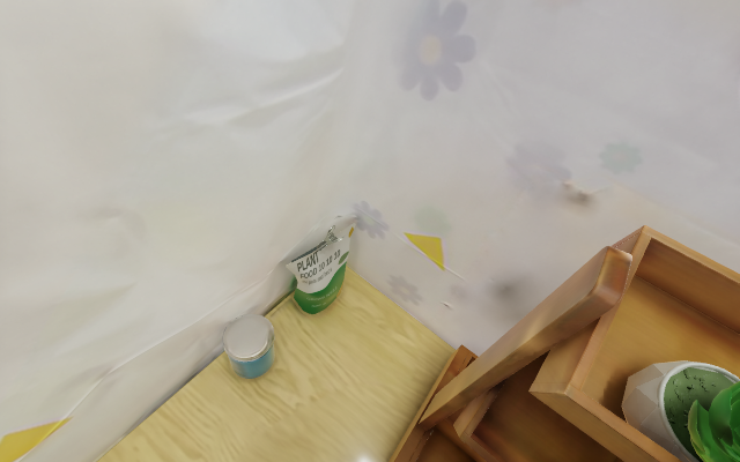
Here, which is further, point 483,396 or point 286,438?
point 286,438

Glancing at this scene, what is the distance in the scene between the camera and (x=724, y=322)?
0.236 m

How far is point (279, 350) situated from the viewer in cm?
54.0

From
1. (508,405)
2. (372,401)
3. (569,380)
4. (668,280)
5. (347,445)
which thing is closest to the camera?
(569,380)

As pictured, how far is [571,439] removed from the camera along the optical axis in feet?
1.054

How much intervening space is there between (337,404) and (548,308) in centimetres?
37.8

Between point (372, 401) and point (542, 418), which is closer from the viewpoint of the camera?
point (542, 418)

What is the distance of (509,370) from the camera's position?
27.2 cm

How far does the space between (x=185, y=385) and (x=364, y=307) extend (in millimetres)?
304

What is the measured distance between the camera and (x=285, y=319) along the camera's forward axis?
0.576 metres

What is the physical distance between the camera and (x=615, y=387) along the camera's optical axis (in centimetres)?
22.2

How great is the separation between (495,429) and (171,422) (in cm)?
41.9

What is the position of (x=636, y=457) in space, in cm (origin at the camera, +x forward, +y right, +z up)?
(18.6, 15.0, -12.8)

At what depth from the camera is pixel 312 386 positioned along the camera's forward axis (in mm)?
514

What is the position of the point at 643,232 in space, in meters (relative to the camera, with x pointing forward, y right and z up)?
(0.222, 0.183, -0.001)

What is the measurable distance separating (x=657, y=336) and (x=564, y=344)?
0.077m

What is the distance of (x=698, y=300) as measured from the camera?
236 mm
